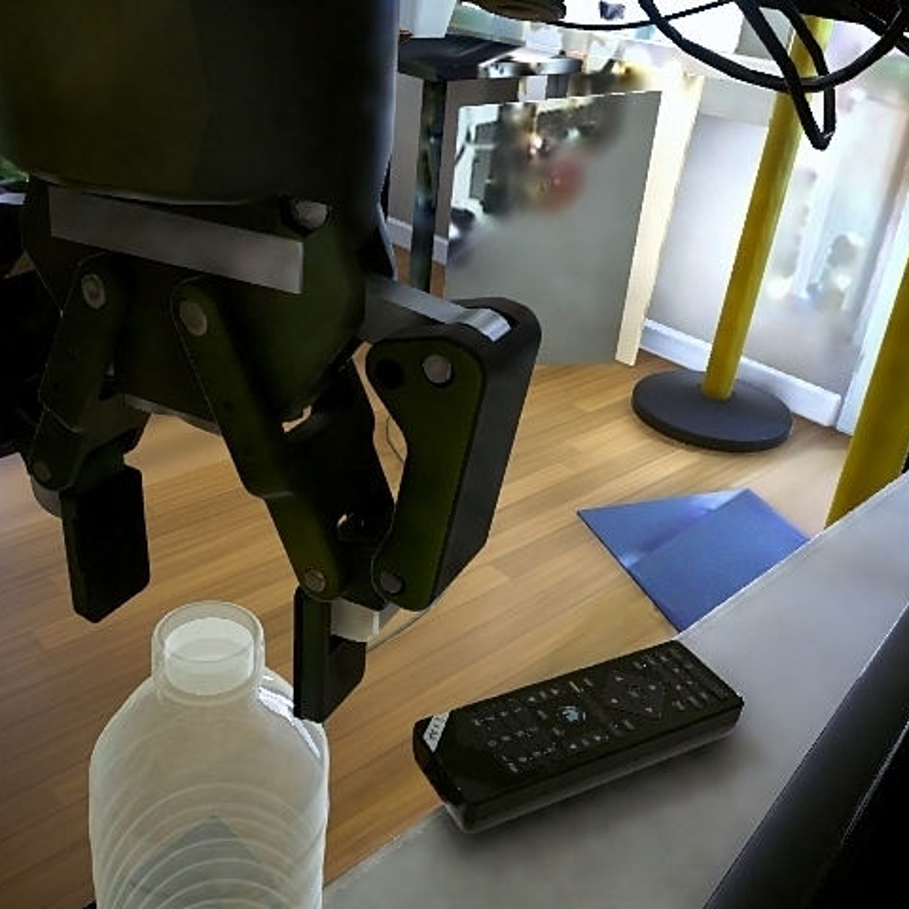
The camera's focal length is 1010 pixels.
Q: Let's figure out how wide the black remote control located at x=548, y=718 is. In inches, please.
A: around 2.3 inches
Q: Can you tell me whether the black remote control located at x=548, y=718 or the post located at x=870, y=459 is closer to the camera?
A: the black remote control
